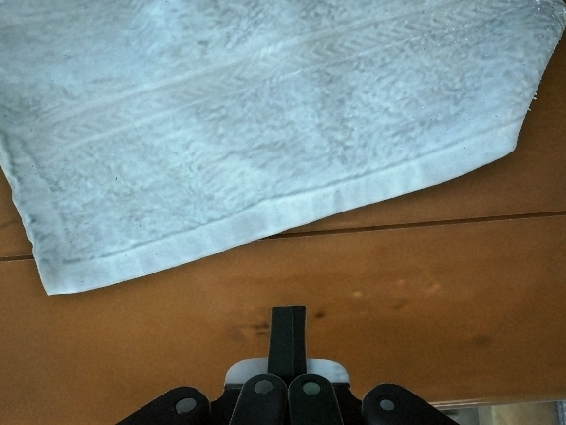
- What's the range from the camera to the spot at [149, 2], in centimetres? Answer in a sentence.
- The spot at [149, 2] appears at a camera distance of 17.6 cm.
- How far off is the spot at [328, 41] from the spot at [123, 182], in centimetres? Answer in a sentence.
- The actual distance between the spot at [123, 182] and the spot at [328, 41] is close to 10.5 cm.
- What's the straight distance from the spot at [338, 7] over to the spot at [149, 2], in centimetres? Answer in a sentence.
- The 3D distance between the spot at [338, 7] and the spot at [149, 2] comes to 7.8 cm.
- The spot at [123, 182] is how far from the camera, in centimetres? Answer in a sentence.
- Measured from the camera, the spot at [123, 182] is 18.4 cm away.
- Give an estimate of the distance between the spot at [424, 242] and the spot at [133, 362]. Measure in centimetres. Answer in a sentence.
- The spot at [133, 362] lies at a distance from the spot at [424, 242] of about 13.9 cm.
